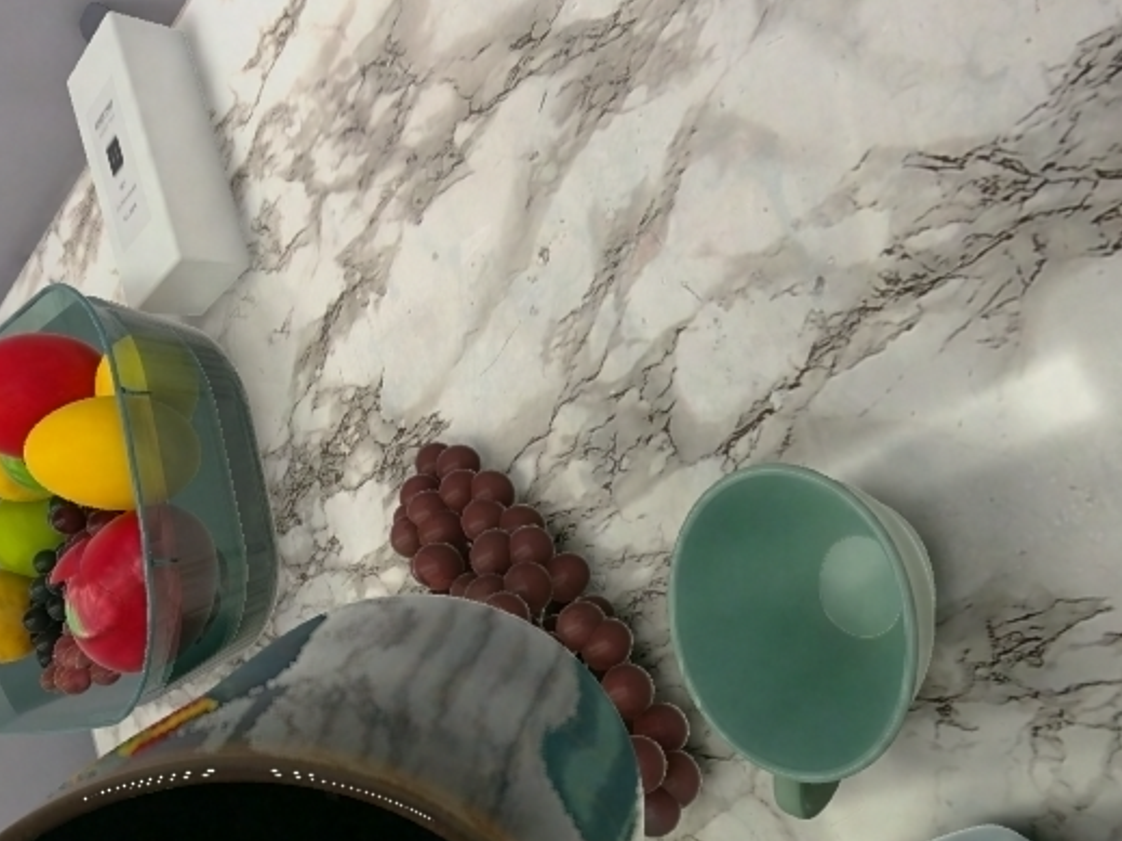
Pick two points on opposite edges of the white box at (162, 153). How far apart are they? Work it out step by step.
Actual size: about 8.3 cm
Edges: (91, 173), (215, 139)
Size in pixels = sqrt((215 - 91)^2 + (173 - 139)^2) = 129 px
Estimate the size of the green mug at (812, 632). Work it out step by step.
Actual size: about 9.1 cm
Edges: (694, 504), (901, 727)
Size in pixels = sqrt((901 - 694)^2 + (727 - 504)^2) = 304 px
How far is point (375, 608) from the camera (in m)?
0.124
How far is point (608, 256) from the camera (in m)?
0.385
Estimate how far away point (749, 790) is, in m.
0.368
